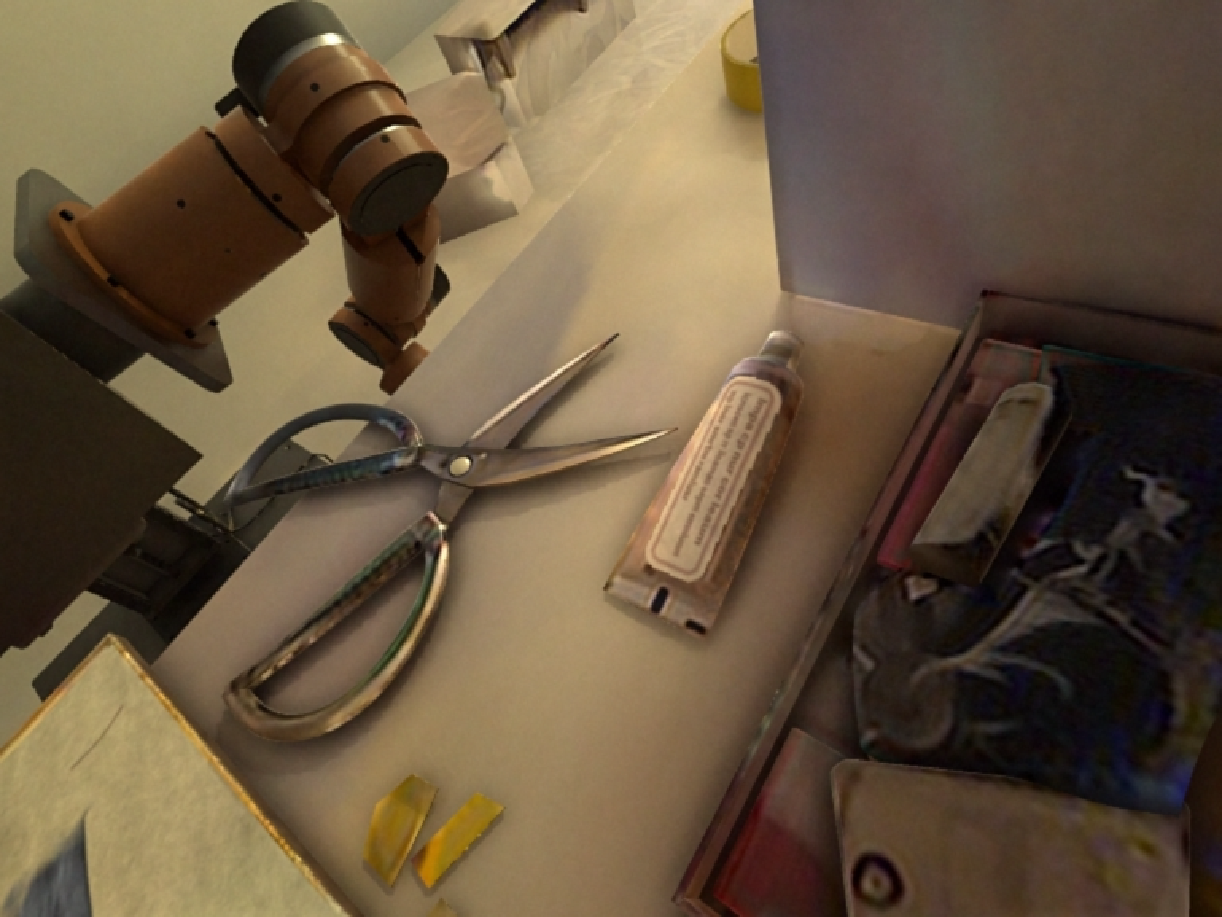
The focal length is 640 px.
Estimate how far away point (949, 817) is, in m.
0.138
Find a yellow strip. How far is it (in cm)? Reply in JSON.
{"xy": [428, 854], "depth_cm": 18.6}
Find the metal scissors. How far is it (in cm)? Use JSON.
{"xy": [489, 470], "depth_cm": 25.3}
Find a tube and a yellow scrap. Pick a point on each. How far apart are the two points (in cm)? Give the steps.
Tube: at (678, 561), depth ≈ 20.9 cm
Yellow scrap: at (389, 822), depth ≈ 19.4 cm
Difference in the image plane ≈ 11.7 cm
Depth difference = 20.9 - 19.4 = 1.5 cm
Total distance = sqrt(difference in the image plane^2 + depth difference^2) = sqrt(11.7^2 + 1.5^2) = 11.8 cm
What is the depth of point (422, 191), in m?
0.668
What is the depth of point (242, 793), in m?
0.205
